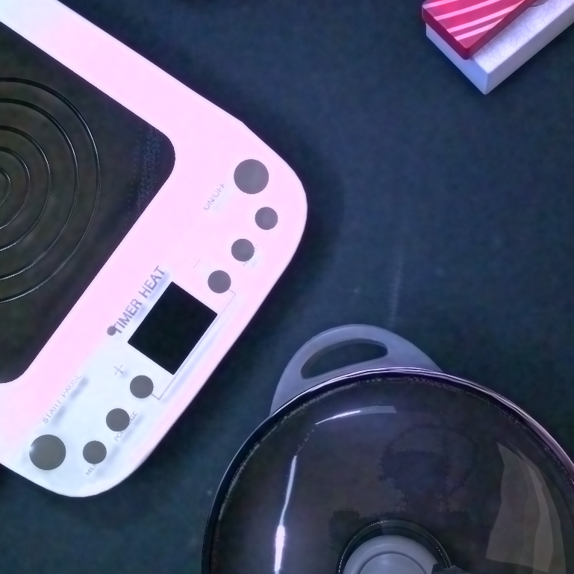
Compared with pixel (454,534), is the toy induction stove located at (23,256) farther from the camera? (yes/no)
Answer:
Yes
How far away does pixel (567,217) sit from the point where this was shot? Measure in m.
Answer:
0.294 m
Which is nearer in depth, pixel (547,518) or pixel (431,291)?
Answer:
Pixel (547,518)
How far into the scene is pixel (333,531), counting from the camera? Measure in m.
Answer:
0.219 m
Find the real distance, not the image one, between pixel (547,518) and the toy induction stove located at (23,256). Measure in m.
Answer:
0.205 m
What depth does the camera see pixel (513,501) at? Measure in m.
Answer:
0.214 m
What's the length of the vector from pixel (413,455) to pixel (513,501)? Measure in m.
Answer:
0.030 m
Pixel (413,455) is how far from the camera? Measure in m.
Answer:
0.221 m
